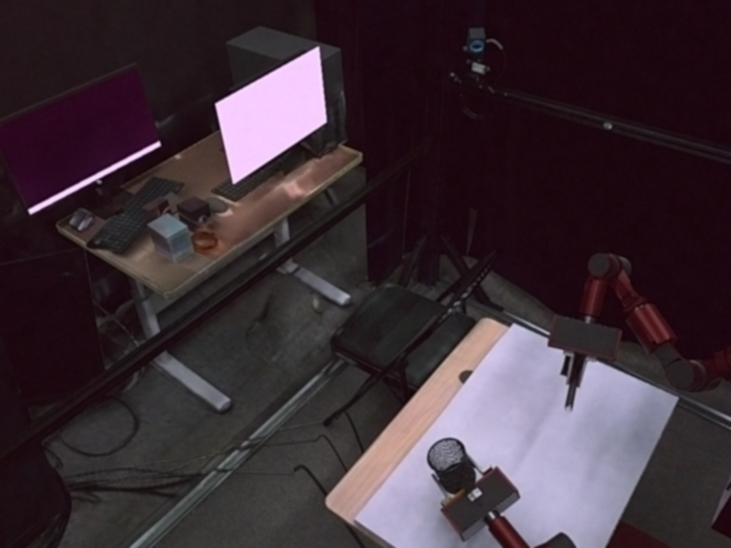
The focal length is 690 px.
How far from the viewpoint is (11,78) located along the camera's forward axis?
228.3 centimetres

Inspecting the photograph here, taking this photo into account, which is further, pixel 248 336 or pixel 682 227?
pixel 248 336

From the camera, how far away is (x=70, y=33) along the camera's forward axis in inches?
94.40

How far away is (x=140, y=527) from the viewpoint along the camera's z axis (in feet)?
7.522

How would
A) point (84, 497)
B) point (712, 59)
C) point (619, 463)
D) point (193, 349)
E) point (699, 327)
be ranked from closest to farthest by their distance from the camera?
point (619, 463) < point (712, 59) < point (84, 497) < point (699, 327) < point (193, 349)

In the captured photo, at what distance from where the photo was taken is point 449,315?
197.0cm

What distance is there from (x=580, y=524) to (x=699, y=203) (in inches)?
50.19

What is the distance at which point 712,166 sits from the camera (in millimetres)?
2239

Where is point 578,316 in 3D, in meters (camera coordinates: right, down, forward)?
(0.878, 0.175, 2.825)

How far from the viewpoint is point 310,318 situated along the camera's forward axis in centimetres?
301.7

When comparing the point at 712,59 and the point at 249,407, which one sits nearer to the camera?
the point at 712,59

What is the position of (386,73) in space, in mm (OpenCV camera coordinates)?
(77, -732, 2497)

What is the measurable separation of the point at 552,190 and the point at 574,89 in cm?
41.7

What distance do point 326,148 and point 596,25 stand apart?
103.3cm

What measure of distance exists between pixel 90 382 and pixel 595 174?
1800mm

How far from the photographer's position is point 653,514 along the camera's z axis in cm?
228.5

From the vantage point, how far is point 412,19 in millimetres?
2405
